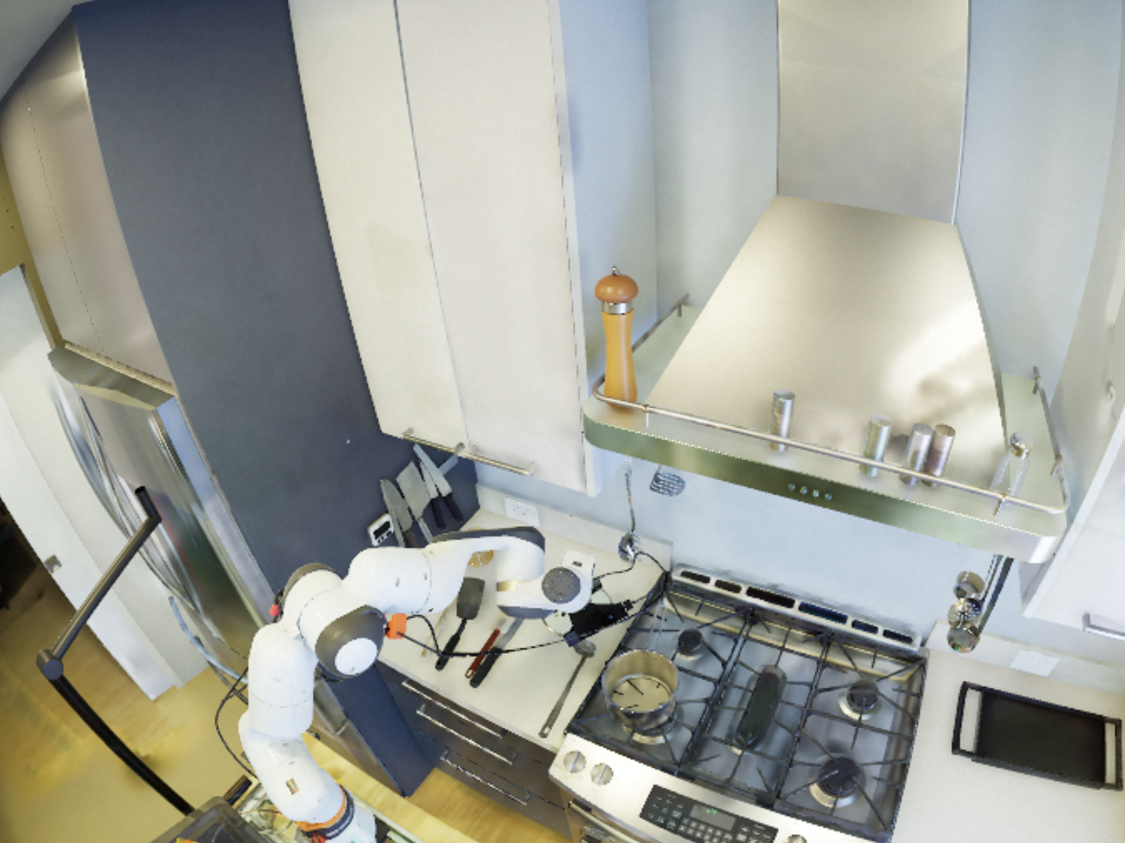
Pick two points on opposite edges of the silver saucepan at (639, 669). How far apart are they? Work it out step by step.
Real size ≈ 16.5 cm
Endpoints: (601, 677), (673, 663)
Apparent size = sqrt((673 - 601)^2 + (677 - 663)^2) = 73 px
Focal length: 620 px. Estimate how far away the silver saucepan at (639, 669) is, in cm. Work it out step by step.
Distance = focal length * real size / apparent size = 620 * 16.5 / 73 = 140.1 cm
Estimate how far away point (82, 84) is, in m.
0.68
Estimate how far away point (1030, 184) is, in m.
0.78
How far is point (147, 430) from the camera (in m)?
1.03
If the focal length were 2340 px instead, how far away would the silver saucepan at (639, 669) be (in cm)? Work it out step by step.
Distance = focal length * real size / apparent size = 2340 * 16.5 / 73 = 528.9 cm
